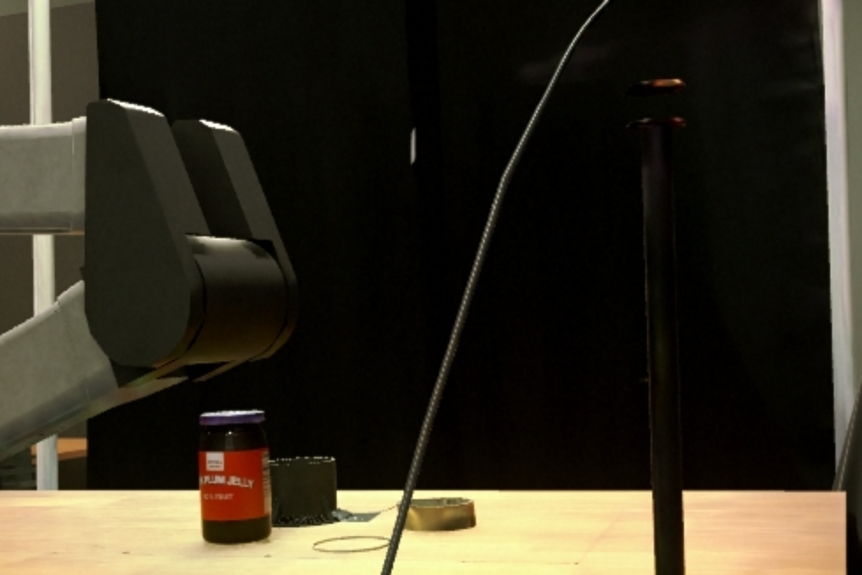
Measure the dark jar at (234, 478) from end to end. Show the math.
True span ≈ 12.0 cm
Edge pixels: (232, 425), (237, 544)
Span in the image = √((237 - 232)² + (544 - 425)²) = 119 px
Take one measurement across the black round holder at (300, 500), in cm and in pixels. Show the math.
True span ≈ 7.1 cm
Edge pixels: (322, 459), (326, 523)
Span in the image = √((326 - 322)² + (523 - 459)²) = 64 px
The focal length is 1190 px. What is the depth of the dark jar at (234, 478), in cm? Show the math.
Depth = focal length · true span / span in the image = 1190 · 12.0 / 119 = 120.0 cm
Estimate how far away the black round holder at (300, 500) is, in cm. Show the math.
Depth = focal length · true span / span in the image = 1190 · 7.1 / 64 = 132.0 cm
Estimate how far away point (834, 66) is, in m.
1.54
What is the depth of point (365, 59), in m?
1.79
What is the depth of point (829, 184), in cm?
154.7
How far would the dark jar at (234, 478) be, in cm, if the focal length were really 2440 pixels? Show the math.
Depth = focal length · true span / span in the image = 2440 · 12.0 / 119 = 246.1 cm
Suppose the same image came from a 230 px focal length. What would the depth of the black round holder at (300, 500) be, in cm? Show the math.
Depth = focal length · true span / span in the image = 230 · 7.1 / 64 = 25.5 cm
